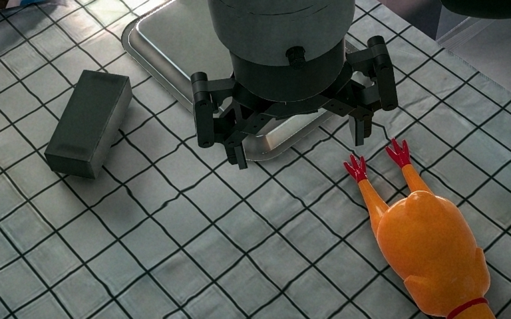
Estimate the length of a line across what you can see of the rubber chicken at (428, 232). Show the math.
True size ≈ 7.5 cm
Edges: (385, 258), (461, 214)
Apparent size = √((461 - 385)² + (258 - 214)²) = 88 px
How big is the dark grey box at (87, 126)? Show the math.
True size ≈ 11.5 cm
Edges: (66, 174), (111, 73)
Apparent size = √((111 - 66)² + (174 - 73)²) = 111 px
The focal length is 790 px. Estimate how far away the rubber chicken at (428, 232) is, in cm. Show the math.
Depth = focal length · true size / apparent size = 790 · 7.5 / 88 = 67.3 cm
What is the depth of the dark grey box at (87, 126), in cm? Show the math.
Depth = focal length · true size / apparent size = 790 · 11.5 / 111 = 81.8 cm
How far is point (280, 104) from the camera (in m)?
0.534
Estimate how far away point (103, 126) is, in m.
0.771
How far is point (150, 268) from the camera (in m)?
0.719
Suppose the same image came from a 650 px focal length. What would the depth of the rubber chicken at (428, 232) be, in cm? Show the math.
Depth = focal length · true size / apparent size = 650 · 7.5 / 88 = 55.4 cm
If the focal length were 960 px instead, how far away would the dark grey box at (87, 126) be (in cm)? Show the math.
Depth = focal length · true size / apparent size = 960 · 11.5 / 111 = 99.5 cm
